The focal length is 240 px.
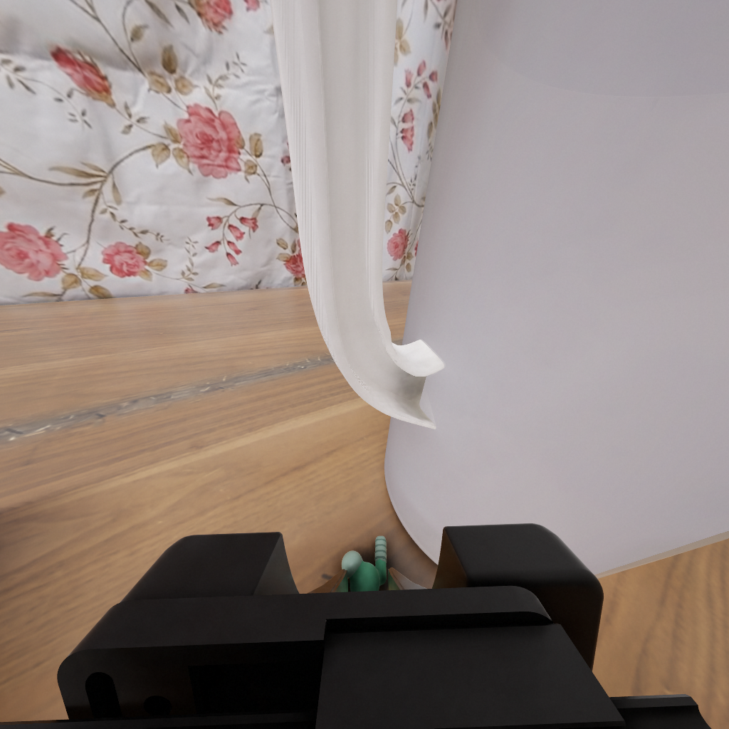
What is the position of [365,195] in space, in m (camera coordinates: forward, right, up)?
(0.048, 0.000, 0.034)

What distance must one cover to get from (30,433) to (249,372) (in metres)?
0.155

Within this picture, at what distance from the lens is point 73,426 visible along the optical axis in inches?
7.43

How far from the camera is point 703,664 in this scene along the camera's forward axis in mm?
120

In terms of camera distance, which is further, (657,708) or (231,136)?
(231,136)

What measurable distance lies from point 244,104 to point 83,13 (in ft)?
0.506

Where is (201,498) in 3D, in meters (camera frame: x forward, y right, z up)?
(0.157, -0.106, -0.087)

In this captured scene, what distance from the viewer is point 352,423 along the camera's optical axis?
220mm

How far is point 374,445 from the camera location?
0.204 meters

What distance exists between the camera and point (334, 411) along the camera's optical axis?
0.757 feet

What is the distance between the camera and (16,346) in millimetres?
257

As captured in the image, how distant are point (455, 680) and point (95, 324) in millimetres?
456

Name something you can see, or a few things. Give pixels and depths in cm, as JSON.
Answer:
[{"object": "earbud", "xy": [353, 563], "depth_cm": 12.7}]

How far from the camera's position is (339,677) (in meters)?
0.026

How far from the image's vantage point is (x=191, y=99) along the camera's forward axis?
12.72 inches

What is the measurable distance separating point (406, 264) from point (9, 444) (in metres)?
0.650

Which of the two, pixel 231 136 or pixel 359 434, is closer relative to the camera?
pixel 359 434

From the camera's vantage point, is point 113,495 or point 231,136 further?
point 231,136
